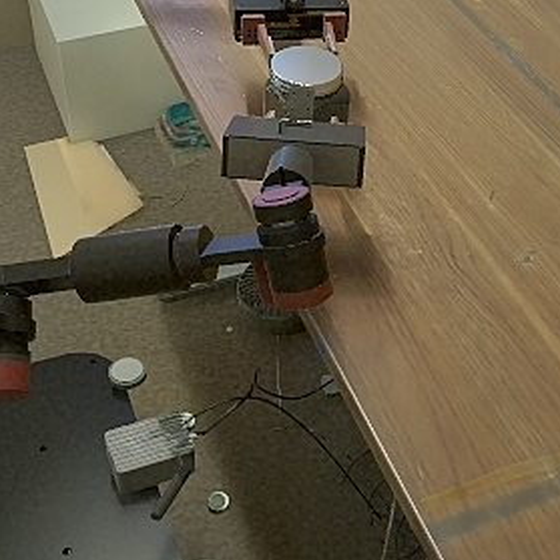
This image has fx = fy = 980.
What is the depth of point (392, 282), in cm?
105.1
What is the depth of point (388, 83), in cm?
135.1
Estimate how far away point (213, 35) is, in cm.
140.0
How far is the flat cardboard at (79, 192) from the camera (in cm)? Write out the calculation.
Physical span ≈ 21.1 cm
Endpoints: (40, 202), (126, 180)
Span in pixels = √((126 - 40)² + (202 - 180)²) = 89 px
Distance = focal length · physical span / span in pixels = 980 · 21.1 / 89 = 232.3 cm
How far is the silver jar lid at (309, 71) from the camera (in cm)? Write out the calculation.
Physical span ≈ 8.3 cm
Endpoints: (268, 71), (343, 71)
Span in pixels = 343 - 268 = 75 px
Distance = focal length · physical span / span in pixels = 980 · 8.3 / 75 = 108.5 cm
